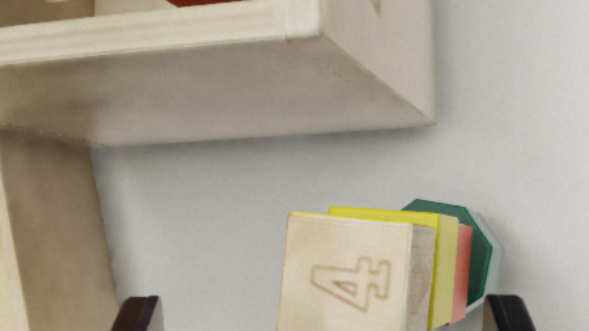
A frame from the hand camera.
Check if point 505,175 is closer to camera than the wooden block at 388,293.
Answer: No
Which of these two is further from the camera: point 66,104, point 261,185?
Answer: Point 261,185
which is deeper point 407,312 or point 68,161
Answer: Point 68,161
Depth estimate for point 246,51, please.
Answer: ~20.7 cm
